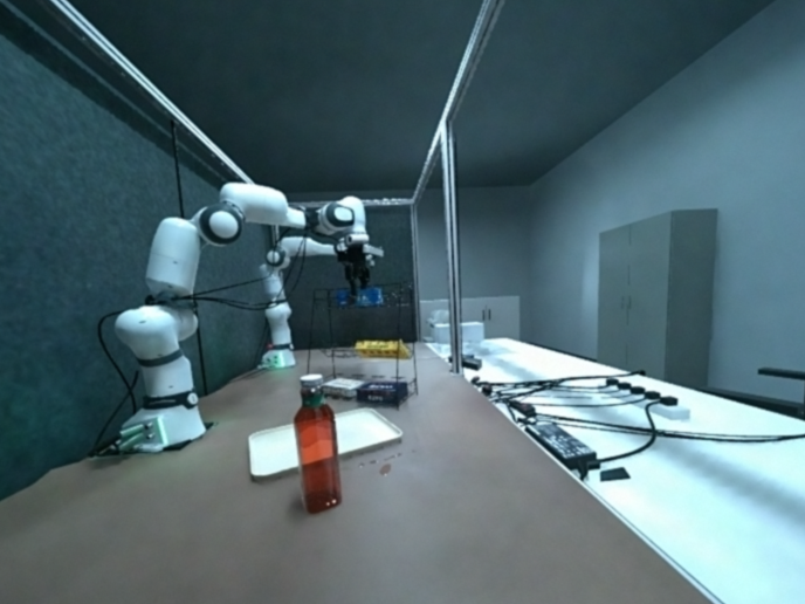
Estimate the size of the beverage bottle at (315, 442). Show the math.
Physical span ≈ 22.8 cm
Edges: (310, 386), (323, 511)
Apparent span = sqrt((323 - 310)^2 + (511 - 386)^2) = 126 px
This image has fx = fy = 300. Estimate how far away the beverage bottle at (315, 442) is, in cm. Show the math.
Depth = focal length * physical span / apparent span = 300 * 22.8 / 126 = 54.3 cm
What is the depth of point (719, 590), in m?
0.385
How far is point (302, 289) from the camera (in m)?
2.582
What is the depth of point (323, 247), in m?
1.944
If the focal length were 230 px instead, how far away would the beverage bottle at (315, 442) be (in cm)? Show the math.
Depth = focal length * physical span / apparent span = 230 * 22.8 / 126 = 41.6 cm
